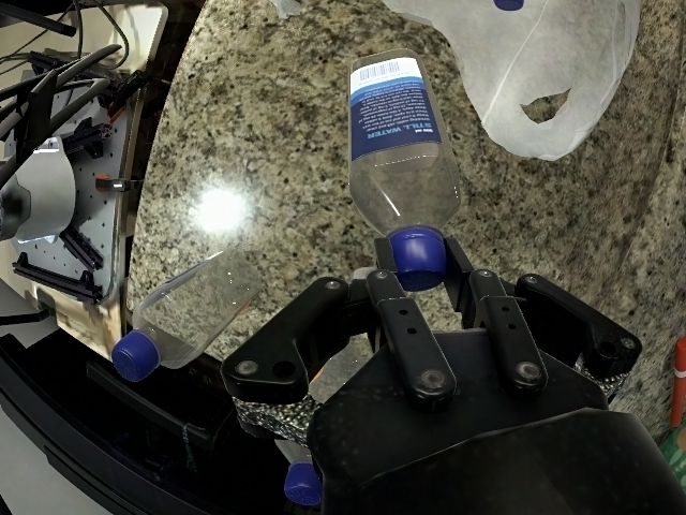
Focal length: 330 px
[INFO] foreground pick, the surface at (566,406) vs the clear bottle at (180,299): the surface at (566,406)
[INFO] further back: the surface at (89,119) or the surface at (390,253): the surface at (89,119)
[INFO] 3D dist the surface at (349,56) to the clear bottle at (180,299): 0.260 m
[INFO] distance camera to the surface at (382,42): 0.263 m
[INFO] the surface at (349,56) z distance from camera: 0.271 m
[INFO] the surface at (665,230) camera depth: 0.165 m
